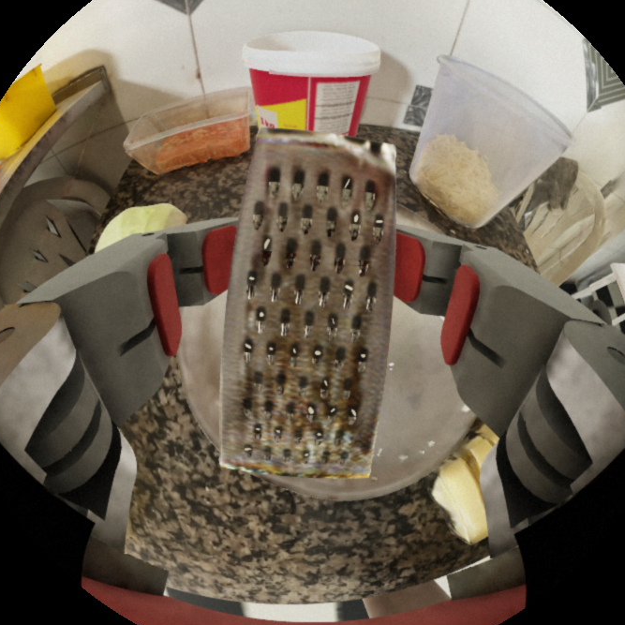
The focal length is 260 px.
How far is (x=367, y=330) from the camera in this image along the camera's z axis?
0.113m

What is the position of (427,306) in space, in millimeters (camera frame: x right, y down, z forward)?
(52, -2, 109)

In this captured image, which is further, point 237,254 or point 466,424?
point 466,424

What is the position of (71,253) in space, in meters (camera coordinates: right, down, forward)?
(-0.598, -0.134, 0.426)

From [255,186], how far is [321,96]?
235 mm

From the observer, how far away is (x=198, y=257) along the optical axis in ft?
0.330

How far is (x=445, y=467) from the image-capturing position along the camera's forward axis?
0.625ft

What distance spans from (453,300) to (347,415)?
0.077m

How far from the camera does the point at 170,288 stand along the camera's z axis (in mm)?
74

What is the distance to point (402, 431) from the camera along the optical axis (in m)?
0.223

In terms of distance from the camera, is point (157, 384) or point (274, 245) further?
point (274, 245)

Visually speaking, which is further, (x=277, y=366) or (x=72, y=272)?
(x=277, y=366)

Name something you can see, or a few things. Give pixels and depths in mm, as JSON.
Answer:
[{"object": "magenta bucket", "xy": [296, 93], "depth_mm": 220}, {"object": "clear rectangular plastic tub", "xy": [211, 131], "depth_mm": 288}, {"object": "tall clear plastic container", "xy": [482, 153], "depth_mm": 198}, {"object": "silver metal box grater", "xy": [345, 217], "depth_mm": 103}]

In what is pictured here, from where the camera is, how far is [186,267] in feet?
0.332

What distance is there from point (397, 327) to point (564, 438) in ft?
0.796

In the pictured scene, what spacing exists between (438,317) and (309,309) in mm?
211

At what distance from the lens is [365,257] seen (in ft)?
0.350

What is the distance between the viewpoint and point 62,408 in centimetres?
2.5
